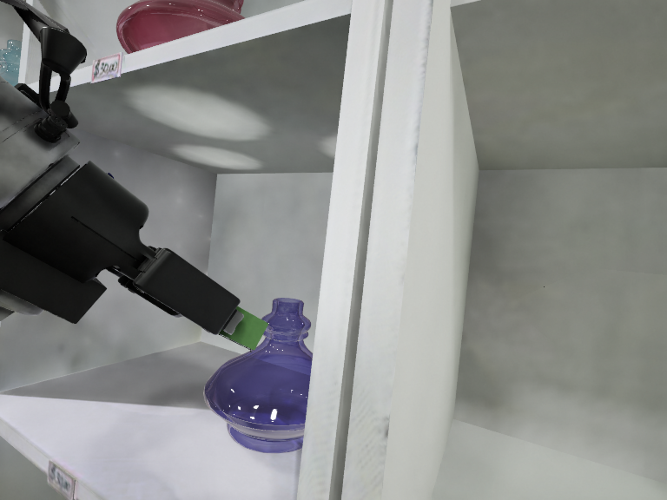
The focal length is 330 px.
Query: Please report the distance between the lens and pixel column 544, row 52.
Result: The camera is 167 millimetres from pixel column 544, row 52.
Query: For this image, determine the depth of pixel column 260, row 323.
Result: 257 millimetres from the camera.
Query: how far between pixel column 627, row 101 and pixel column 547, row 49
Result: It's about 88 millimetres.
Query: Of pixel column 627, row 101 and pixel column 547, row 49, which is a longer way from the camera?
Result: Pixel column 627, row 101 is further.
Query: What is the distance between the camera and pixel column 480, row 13?
Result: Around 146 millimetres.
Query: Is pixel column 573, row 139 set back farther from the camera than pixel column 8, row 95?
Result: yes
